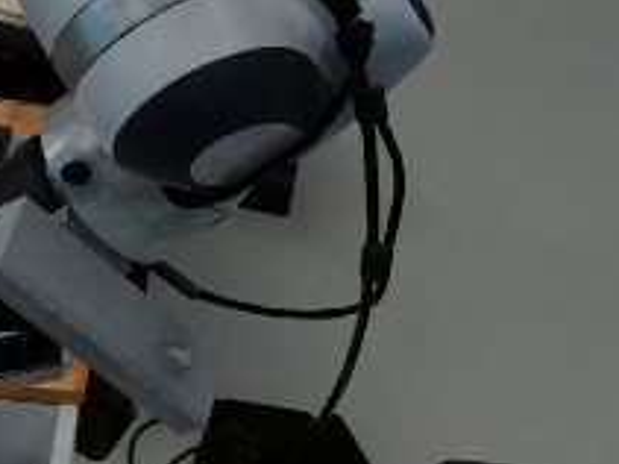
(1) What's the straight distance from the point at [330, 227] over to the point at [250, 4]?
1. 124.5 cm 2. 183.3 cm 3. 84.5 cm
Solution: 2. 183.3 cm
(2) Distance of the point at [60, 427] from camera < 200 cm?
1. No 2. Yes
Solution: 2. Yes
(3) the point at [250, 4] or the point at [532, 444] nearer to camera
1. the point at [250, 4] 2. the point at [532, 444]
Solution: 1. the point at [250, 4]
(4) Need the farther of the point at [256, 121] and the point at [330, 227] from the camera.
1. the point at [330, 227] 2. the point at [256, 121]
Solution: 1. the point at [330, 227]
(5) Measure how much further back the point at [309, 224] is relative to the point at [13, 239].
1. 276.9 cm 2. 177.7 cm
Solution: 2. 177.7 cm
(6) distance from the point at [256, 121] to the point at [60, 427]?
1. 73.2 cm 2. 104.6 cm 3. 51.2 cm 4. 149.4 cm
Solution: 3. 51.2 cm
